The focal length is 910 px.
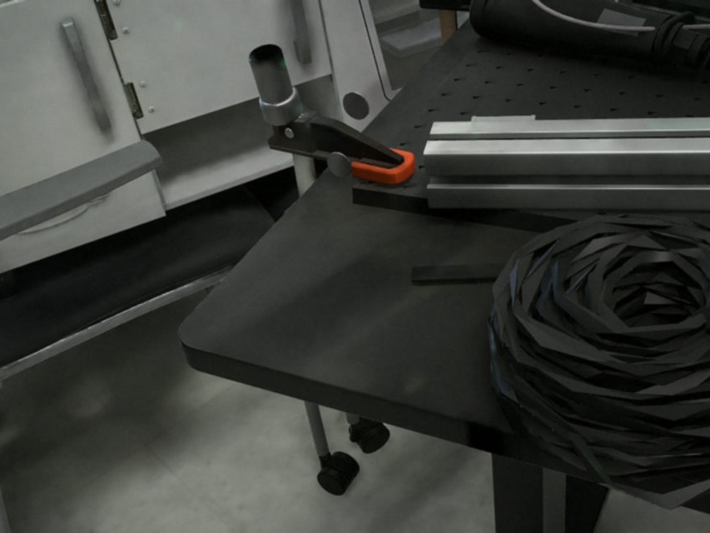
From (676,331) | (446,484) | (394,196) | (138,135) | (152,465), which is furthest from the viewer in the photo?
(152,465)

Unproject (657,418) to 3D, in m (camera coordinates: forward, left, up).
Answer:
(0.391, -0.129, -0.065)

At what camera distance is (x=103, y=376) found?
1684mm

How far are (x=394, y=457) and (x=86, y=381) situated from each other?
24.20 inches

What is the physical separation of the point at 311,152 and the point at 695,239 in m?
0.266

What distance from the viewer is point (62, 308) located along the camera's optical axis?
1079 millimetres

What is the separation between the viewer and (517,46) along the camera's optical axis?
0.744 m

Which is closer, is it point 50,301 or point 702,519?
point 50,301

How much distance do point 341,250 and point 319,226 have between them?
3.3 cm

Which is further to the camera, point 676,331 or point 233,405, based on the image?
point 233,405

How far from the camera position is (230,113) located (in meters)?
1.292

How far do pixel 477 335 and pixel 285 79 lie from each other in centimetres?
23.1

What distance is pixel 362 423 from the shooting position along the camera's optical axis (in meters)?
1.414

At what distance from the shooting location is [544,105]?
65.8 cm

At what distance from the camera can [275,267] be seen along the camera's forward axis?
56.9 cm

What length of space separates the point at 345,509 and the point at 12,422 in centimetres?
65.4

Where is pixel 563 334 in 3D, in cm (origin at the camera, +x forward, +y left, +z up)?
(42.4, -9.6, -3.1)

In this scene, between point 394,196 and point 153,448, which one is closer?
point 394,196

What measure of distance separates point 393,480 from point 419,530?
102 millimetres

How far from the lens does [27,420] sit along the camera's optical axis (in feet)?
5.300

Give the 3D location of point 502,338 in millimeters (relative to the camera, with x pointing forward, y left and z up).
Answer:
(437, -71, -34)

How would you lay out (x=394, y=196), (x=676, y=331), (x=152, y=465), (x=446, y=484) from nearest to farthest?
(x=676, y=331) → (x=394, y=196) → (x=446, y=484) → (x=152, y=465)

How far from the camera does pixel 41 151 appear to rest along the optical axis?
3.342 feet
